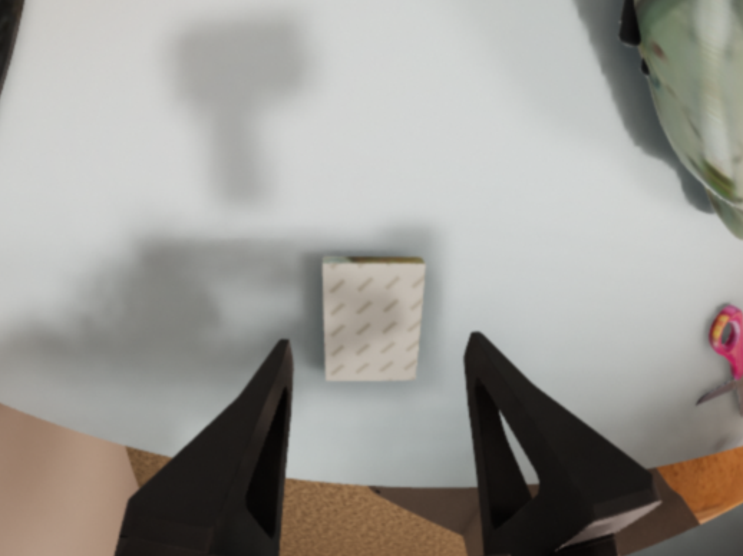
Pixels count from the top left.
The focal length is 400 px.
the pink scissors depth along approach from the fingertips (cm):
0.8
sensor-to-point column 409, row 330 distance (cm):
14.7
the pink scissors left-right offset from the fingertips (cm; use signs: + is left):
-21.2
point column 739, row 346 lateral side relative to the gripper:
right
